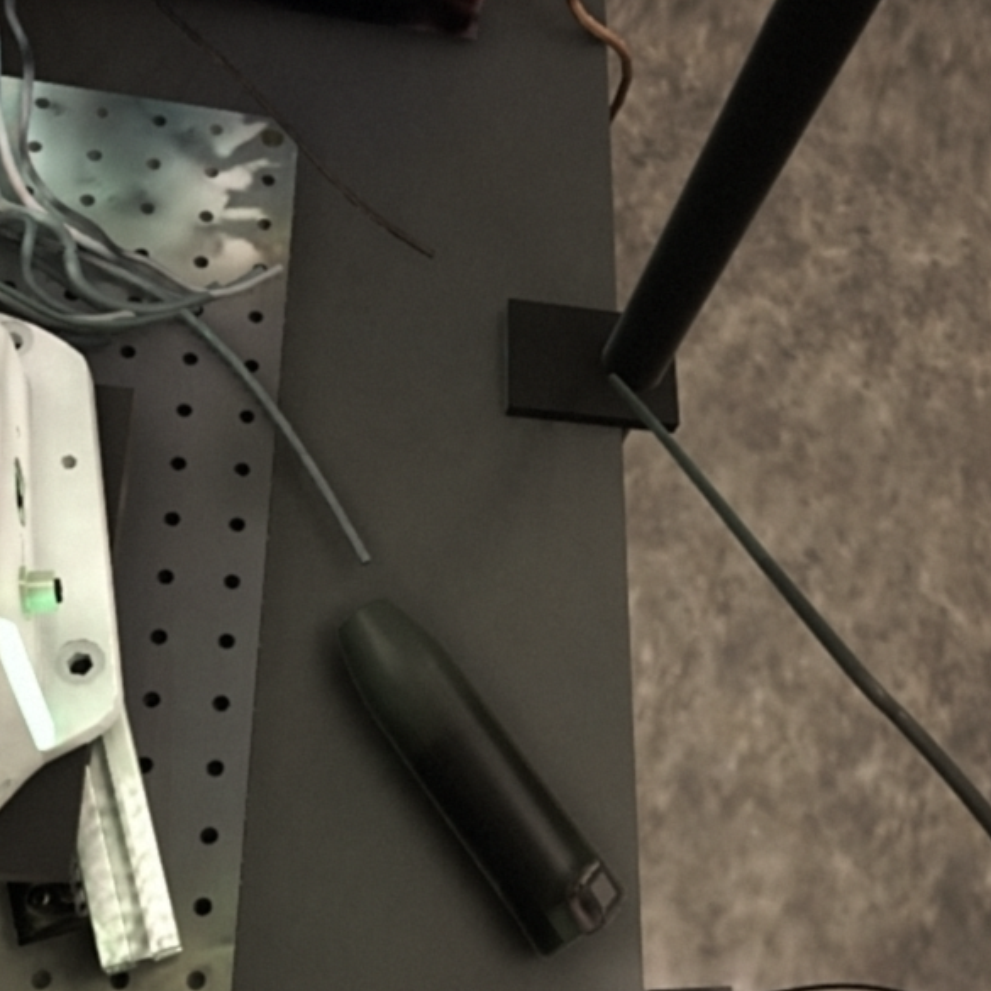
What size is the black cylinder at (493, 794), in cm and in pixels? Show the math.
Real span ≈ 15.0 cm
Edges: (362, 605), (591, 934)
Span in the image = √((591 - 362)² + (934 - 605)²) = 401 px
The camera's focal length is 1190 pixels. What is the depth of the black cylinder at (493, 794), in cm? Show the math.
Depth = focal length × real span / span in the image = 1190 × 15.0 / 401 = 44.5 cm
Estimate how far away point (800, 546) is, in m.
1.52
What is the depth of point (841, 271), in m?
1.73
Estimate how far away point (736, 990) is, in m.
1.28
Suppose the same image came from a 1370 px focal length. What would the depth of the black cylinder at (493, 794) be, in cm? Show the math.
Depth = focal length × real span / span in the image = 1370 × 15.0 / 401 = 51.2 cm
